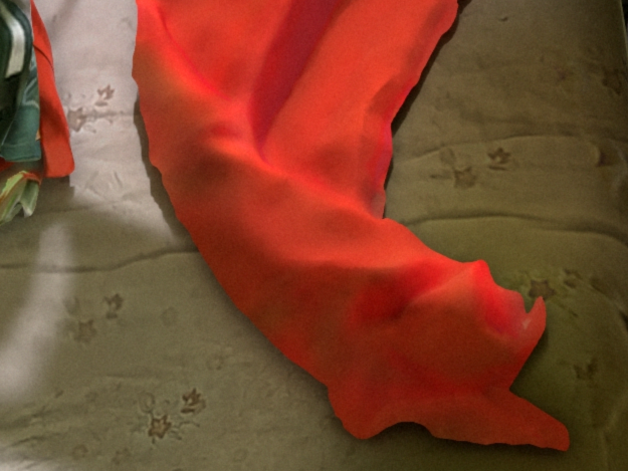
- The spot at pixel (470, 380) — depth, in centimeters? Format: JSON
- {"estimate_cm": 228}
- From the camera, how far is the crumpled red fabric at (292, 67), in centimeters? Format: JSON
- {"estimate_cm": 242}
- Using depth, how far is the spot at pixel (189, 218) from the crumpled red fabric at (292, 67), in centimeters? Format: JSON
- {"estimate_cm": 13}
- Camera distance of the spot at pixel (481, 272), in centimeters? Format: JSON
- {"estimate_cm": 231}
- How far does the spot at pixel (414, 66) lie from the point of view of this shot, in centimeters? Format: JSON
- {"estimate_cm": 241}
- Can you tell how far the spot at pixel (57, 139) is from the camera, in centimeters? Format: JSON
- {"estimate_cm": 240}
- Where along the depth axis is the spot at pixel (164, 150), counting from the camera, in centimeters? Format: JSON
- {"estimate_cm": 240}
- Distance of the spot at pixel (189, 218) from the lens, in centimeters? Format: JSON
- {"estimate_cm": 238}
